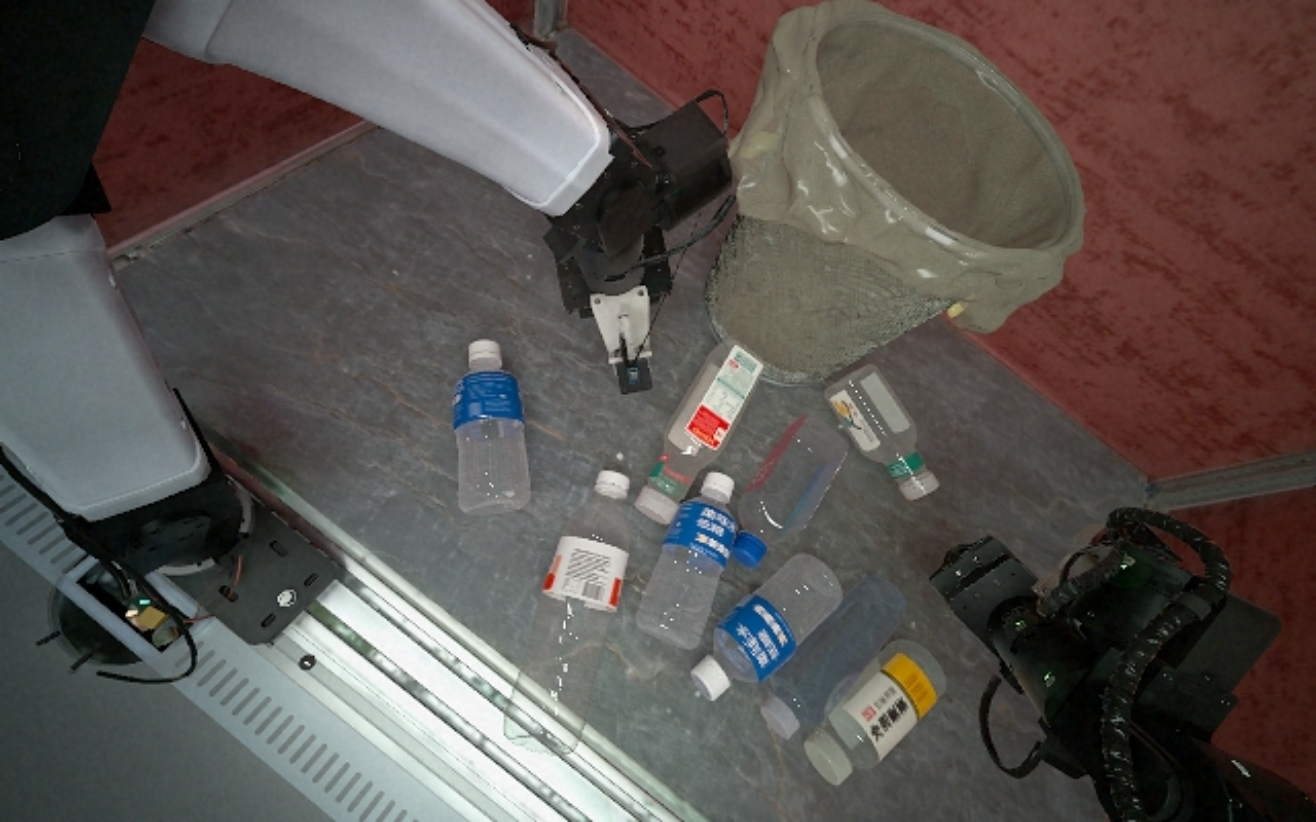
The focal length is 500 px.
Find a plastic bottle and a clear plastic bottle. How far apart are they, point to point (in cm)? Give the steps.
Plastic bottle: pixel (872, 728), depth ≈ 43.4 cm
Clear plastic bottle: pixel (860, 414), depth ≈ 57.8 cm
Offset across the image ≈ 27.8 cm
Depth offset = 57.8 - 43.4 = 14.4 cm
Total distance = sqrt(offset across the image^2 + depth offset^2) = sqrt(27.8^2 + 14.4^2) = 31.3 cm
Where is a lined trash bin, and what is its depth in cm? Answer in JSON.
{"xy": [936, 91], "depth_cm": 48.9}
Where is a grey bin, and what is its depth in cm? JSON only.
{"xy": [936, 305], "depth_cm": 43.4}
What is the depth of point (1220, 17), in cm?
42.7
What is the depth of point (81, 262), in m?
0.151
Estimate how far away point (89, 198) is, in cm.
13.3
